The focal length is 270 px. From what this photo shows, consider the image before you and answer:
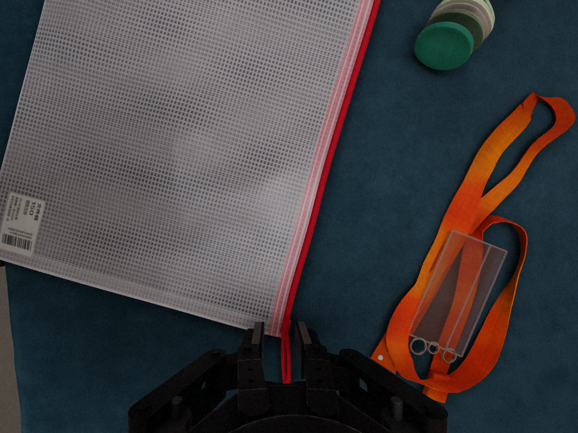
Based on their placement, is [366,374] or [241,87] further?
[241,87]

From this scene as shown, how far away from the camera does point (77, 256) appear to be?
20.2 centimetres

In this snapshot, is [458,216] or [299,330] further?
[458,216]

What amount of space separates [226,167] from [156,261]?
9.2 centimetres

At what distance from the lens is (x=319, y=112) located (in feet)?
0.694

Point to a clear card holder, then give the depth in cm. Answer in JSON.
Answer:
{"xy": [461, 261], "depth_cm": 21.9}

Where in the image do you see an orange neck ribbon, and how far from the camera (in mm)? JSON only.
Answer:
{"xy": [480, 357], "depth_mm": 220}

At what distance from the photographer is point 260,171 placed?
0.207 metres

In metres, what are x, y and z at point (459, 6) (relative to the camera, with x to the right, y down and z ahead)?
(0.110, -0.137, 0.185)

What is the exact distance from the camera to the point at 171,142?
19.8 cm

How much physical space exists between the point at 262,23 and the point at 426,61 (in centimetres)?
12.7

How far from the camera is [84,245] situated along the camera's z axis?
202 millimetres

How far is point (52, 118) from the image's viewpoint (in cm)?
19.8

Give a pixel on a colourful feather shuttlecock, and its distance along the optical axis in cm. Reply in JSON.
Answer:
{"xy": [463, 37], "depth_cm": 18.4}

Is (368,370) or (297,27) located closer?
(368,370)

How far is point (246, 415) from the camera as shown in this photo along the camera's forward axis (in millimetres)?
98

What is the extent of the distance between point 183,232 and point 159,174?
0.048 metres

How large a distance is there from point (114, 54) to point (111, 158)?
0.078 metres

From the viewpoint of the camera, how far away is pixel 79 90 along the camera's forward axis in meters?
0.198

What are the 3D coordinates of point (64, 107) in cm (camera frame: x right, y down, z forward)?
(-17.3, -8.4, 19.8)
